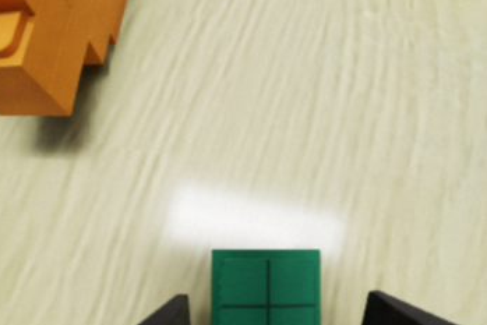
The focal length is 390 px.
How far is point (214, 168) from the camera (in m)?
0.15
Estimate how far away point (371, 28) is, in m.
0.17
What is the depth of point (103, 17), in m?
0.14
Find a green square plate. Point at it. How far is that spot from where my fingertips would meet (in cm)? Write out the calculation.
Where the fingertips would meet: pixel (279, 313), depth ≈ 9.9 cm
Green square plate: pixel (256, 314), depth ≈ 10.3 cm
Forward = object depth - fingertip depth = 10.3 - 9.9 = 0.4 cm
Right of the fingertips ≈ -0.6 cm
Down from the fingertips ≈ 0.2 cm
Total distance = √(forward² + right² + down²) = √(0.4² + (-0.6)² + 0.2²) = 0.7 cm
